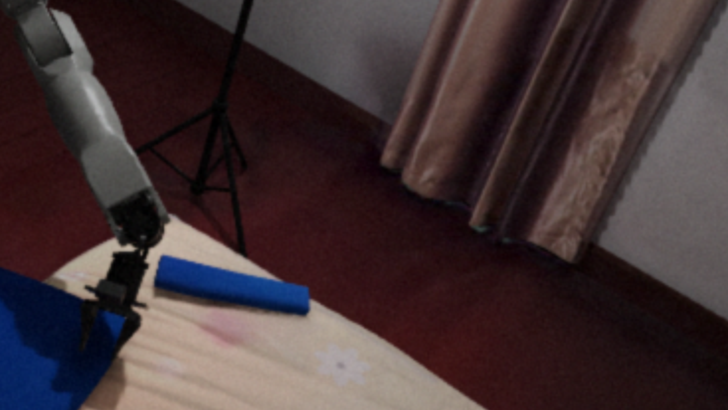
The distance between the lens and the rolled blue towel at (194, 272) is 7 feet.
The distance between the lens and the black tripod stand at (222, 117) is 10 feet.
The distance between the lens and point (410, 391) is 6 feet.
